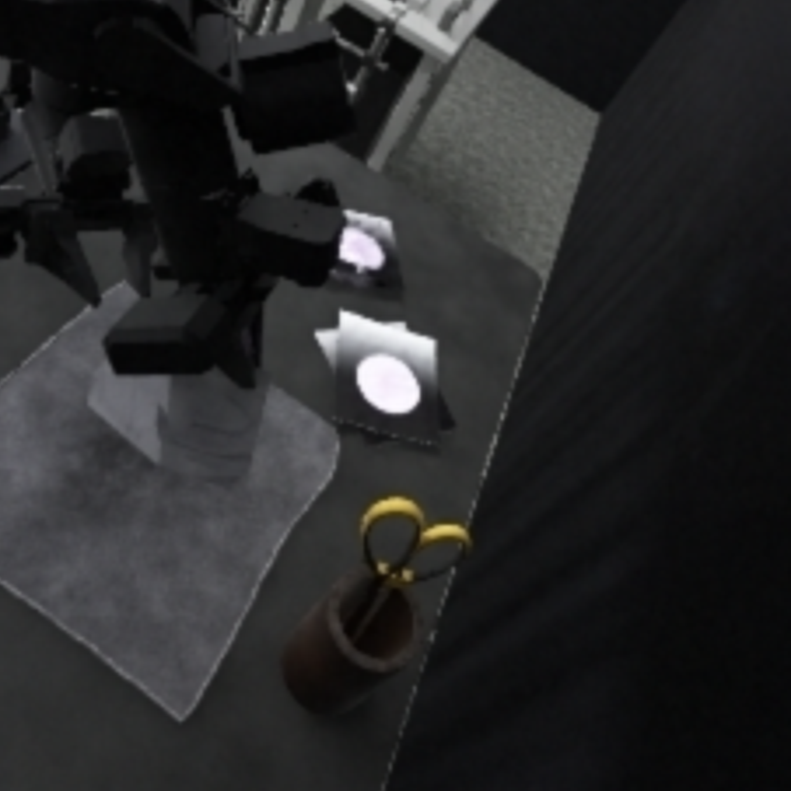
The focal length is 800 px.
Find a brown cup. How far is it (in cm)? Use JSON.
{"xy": [327, 659], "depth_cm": 60.6}
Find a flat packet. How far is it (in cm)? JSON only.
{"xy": [404, 386], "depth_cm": 92.9}
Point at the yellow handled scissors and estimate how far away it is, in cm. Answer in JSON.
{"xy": [411, 547], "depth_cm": 59.8}
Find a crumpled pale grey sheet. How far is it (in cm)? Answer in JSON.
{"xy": [222, 432], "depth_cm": 57.2}
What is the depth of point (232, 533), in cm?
73.1
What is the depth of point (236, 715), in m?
0.636
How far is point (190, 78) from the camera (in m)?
0.396
